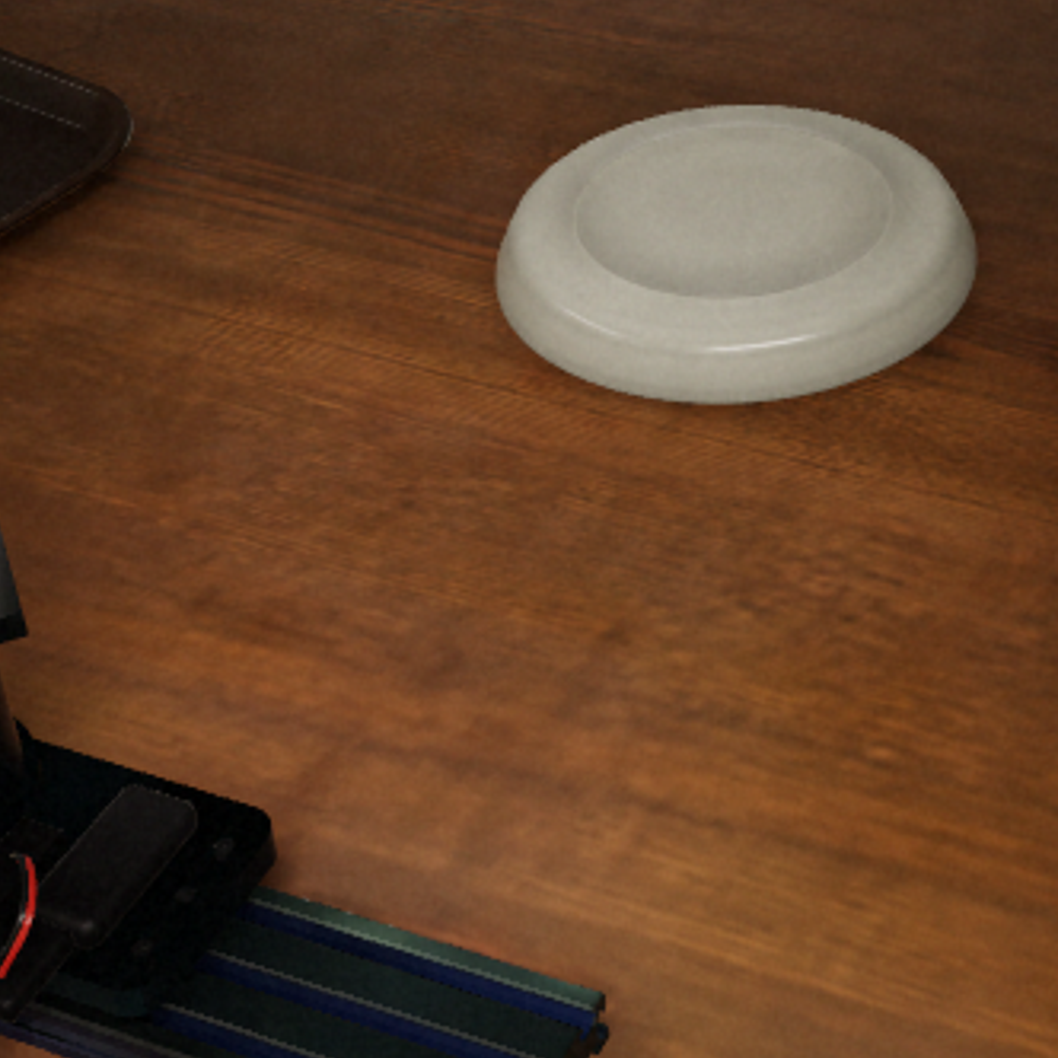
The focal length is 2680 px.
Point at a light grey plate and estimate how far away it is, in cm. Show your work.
Pixel: (616, 269)
Edges: (497, 254), (977, 254)
Size in the image = 977 - 497 = 480 px
Actual size ≈ 18.0 cm
Distance from the camera = focal length * actual size / size in the image = 2680 * 18.0 / 480 = 100.5 cm
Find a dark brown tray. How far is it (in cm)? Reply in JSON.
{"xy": [49, 113], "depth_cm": 114.4}
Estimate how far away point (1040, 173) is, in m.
1.071
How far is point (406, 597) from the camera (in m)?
0.875
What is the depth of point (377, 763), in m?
0.812
